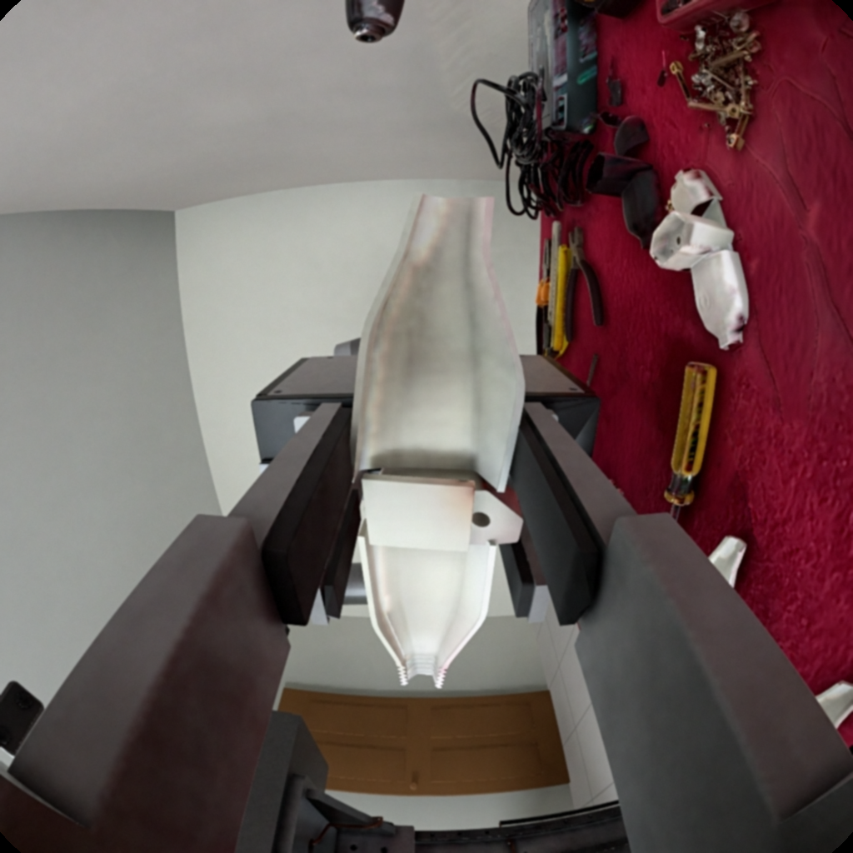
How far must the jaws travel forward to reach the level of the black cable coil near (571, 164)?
11 in
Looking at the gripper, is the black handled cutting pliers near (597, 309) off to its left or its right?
Right
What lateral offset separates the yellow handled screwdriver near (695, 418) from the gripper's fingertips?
5 in to the right
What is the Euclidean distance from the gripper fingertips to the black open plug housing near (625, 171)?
10 in
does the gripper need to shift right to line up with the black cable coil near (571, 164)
Yes
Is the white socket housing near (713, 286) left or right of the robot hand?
Right
